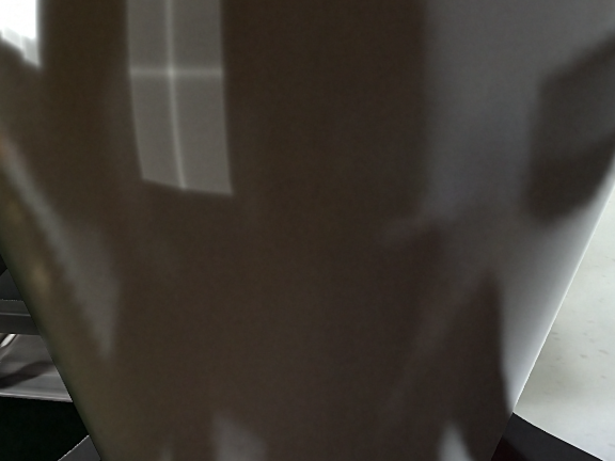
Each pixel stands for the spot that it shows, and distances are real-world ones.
Operator: Measure the straight-line distance from the spot at <609, 335> to the spot at <579, 173>.
Robot: 12.3 inches
Operator: Determine the distance from the spot at <28, 155> to the spot at <153, 30>.
Robot: About 0.4 inches, straight-line.
Operator: Distance of the spot at <28, 155> from the lens?
Robot: 0.9 inches from the camera.
Operator: If I'm looking through this camera, how far away is the spot at <579, 173>?
Robot: 1.1 inches from the camera.
Operator: Depth comparison between the spot at <609, 335> and the spot at <17, 229>: which is farther?
Robot: It would be the spot at <609, 335>.
Operator: What depth would a depth sensor at the camera report for the spot at <153, 30>?
Robot: Roughly 0.8 inches from the viewpoint.
